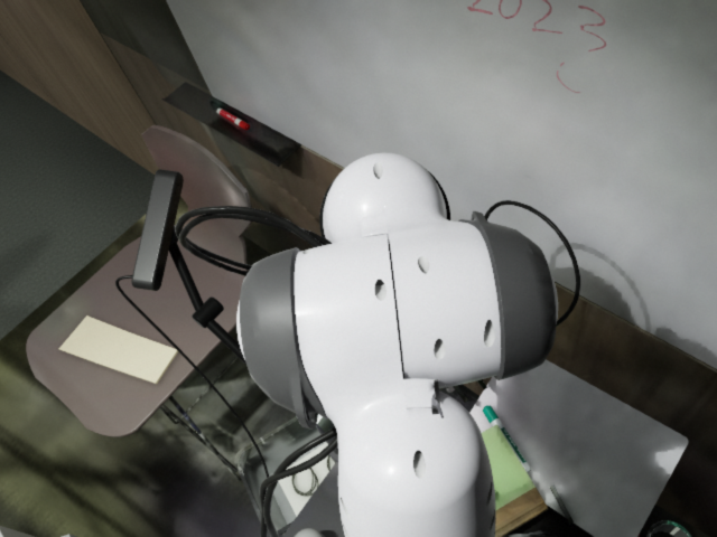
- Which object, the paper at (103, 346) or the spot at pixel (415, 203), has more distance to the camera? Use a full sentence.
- Checking the paper at (103, 346) against the spot at pixel (415, 203), the farther from the camera turns out to be the paper at (103, 346).
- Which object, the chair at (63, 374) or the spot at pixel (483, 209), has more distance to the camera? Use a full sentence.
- Checking the chair at (63, 374) against the spot at pixel (483, 209), the farther from the camera turns out to be the chair at (63, 374).
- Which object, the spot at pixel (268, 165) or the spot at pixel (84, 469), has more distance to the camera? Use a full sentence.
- Checking the spot at pixel (268, 165) against the spot at pixel (84, 469), the farther from the camera turns out to be the spot at pixel (84, 469).
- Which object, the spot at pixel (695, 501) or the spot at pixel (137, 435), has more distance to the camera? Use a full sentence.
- Checking the spot at pixel (695, 501) against the spot at pixel (137, 435), the farther from the camera turns out to be the spot at pixel (137, 435).
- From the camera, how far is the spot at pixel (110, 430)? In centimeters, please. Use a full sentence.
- In this image, the depth of the spot at pixel (110, 430) is roughly 128 centimeters.
